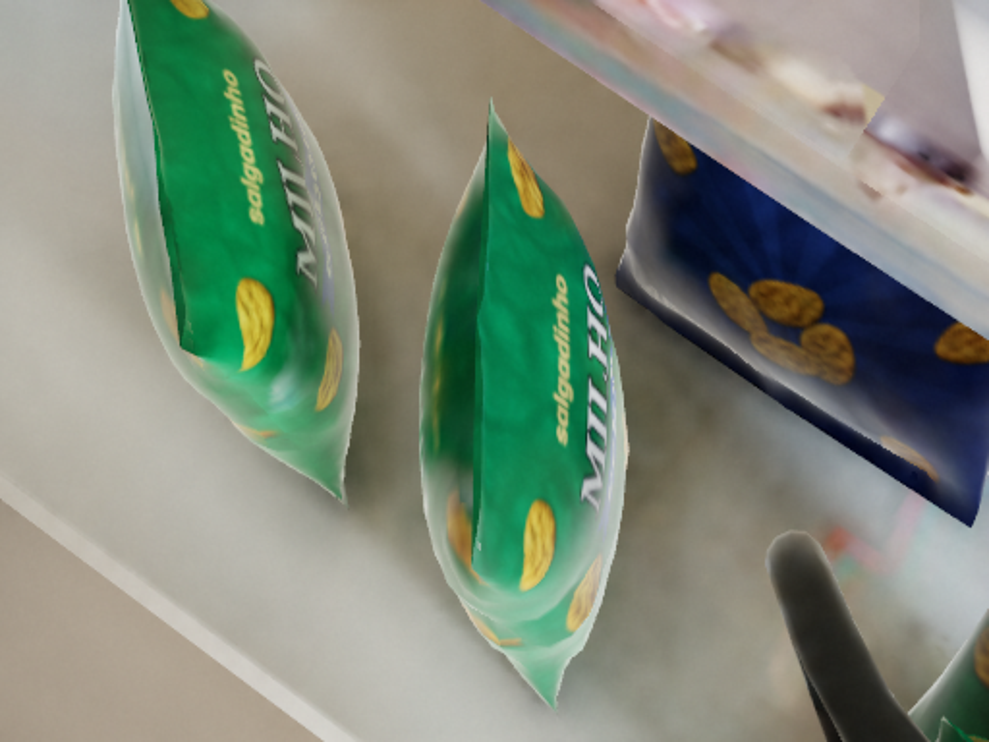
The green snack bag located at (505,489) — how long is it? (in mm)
174 mm
